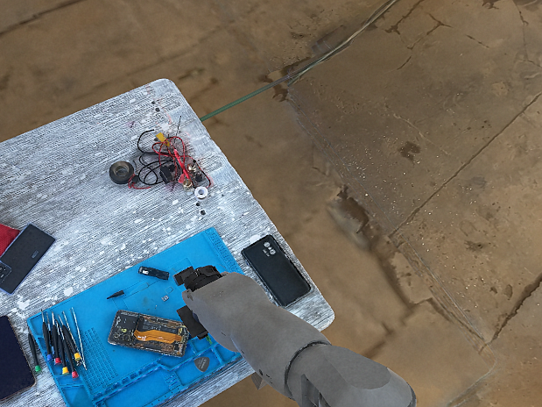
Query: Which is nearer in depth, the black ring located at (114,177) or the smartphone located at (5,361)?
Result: The smartphone.
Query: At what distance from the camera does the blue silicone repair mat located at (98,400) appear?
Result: 122 centimeters.
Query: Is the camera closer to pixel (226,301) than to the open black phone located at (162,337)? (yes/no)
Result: Yes.
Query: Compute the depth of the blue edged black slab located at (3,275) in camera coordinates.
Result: 134 centimeters.
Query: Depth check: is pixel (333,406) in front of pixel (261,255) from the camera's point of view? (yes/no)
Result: Yes.
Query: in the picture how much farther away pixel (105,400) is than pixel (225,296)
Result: 25 centimeters.
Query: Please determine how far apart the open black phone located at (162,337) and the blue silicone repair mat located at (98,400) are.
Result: 18 centimeters.
